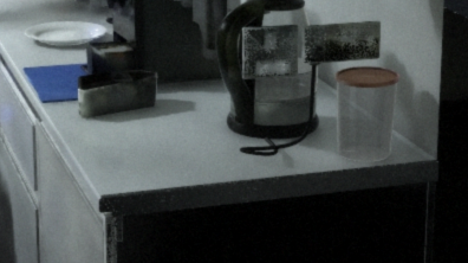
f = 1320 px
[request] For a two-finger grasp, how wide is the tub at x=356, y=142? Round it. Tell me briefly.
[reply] Maybe 9 cm.
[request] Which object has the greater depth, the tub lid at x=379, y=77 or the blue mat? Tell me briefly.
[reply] The blue mat is further away.
